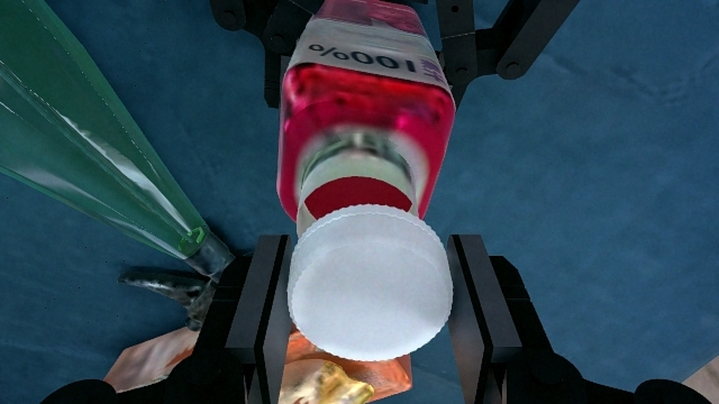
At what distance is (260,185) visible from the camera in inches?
13.34

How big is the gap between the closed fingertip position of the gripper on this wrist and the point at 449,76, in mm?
108

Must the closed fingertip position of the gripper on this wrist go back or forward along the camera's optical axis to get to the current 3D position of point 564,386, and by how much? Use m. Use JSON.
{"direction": "back", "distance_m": 0.041}

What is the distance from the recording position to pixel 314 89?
15.1cm

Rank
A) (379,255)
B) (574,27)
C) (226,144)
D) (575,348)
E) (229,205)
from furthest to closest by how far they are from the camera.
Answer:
(575,348) → (229,205) → (226,144) → (574,27) → (379,255)

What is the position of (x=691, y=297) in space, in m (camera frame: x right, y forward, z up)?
(0.255, 0.389, -0.074)

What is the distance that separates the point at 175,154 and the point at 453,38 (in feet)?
0.69

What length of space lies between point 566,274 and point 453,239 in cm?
29.8

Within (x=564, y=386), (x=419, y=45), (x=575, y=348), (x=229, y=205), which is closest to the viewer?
(x=564, y=386)

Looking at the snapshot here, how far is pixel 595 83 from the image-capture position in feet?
0.99

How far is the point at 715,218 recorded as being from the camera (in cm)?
35.1

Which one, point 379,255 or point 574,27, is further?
point 574,27

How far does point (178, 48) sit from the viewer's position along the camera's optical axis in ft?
0.95

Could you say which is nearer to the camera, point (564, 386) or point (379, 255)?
point (564, 386)

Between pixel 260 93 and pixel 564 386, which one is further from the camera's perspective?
pixel 260 93

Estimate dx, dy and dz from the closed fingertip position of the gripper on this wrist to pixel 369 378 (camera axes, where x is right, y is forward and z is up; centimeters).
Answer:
(0.4, 24.1, -10.8)

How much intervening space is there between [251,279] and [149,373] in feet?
1.05

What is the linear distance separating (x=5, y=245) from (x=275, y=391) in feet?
1.17

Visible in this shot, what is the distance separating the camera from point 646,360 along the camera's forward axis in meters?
0.43

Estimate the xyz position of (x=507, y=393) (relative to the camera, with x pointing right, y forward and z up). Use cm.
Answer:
(2.3, 7.8, -3.0)

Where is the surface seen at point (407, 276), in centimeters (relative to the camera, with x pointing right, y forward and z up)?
(1.0, 11.1, -1.6)

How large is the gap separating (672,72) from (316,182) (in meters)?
0.27

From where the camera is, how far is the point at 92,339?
41.6 centimetres

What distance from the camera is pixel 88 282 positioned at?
38.4 centimetres

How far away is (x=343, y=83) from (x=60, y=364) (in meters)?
0.41

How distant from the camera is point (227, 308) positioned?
0.10 metres

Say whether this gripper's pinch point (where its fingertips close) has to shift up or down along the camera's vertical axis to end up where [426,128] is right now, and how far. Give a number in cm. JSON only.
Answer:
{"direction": "up", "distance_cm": 4.0}
